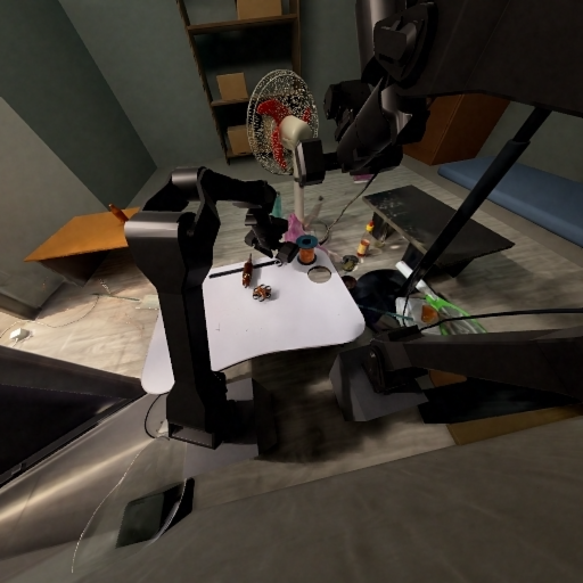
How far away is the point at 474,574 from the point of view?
0.150 meters

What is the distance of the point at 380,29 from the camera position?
0.481 feet

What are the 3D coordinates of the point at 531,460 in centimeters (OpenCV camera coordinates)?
(43.9, 30.9, 31.5)

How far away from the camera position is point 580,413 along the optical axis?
0.500m

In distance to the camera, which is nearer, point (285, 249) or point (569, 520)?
point (569, 520)

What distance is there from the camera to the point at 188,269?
0.189m

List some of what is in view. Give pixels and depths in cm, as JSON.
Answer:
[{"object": "copper wire spool", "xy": [305, 253], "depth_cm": 59.0}]

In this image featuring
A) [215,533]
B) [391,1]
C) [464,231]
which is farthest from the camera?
[464,231]

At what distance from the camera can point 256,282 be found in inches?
23.17

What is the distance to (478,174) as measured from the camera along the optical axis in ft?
4.360

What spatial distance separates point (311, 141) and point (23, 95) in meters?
2.011

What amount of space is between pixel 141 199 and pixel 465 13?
7.727ft

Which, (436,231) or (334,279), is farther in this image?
(436,231)

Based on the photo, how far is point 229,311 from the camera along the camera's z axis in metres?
0.527

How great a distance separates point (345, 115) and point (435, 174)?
1.940 meters

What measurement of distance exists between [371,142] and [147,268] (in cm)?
31.8

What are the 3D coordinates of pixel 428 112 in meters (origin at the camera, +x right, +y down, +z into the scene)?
(0.138, -0.181, 0.173)

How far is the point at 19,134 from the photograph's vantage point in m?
0.972
